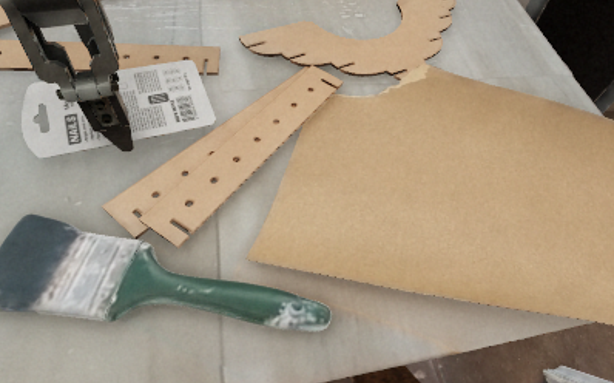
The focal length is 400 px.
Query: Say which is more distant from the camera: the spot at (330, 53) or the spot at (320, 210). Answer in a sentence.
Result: I think the spot at (330, 53).
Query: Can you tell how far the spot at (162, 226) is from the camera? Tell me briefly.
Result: Depth: 262 mm.
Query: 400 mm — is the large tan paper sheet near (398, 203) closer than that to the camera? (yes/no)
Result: Yes.
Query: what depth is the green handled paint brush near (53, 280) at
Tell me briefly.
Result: Close to 233 mm.
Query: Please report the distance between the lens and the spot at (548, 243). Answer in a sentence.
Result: It's about 272 mm away.
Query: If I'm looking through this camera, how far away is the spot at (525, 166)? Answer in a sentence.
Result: It's about 311 mm away.
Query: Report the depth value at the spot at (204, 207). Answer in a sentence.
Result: It's 271 mm away.
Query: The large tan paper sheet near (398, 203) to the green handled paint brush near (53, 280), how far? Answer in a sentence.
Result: It comes to 219 mm.
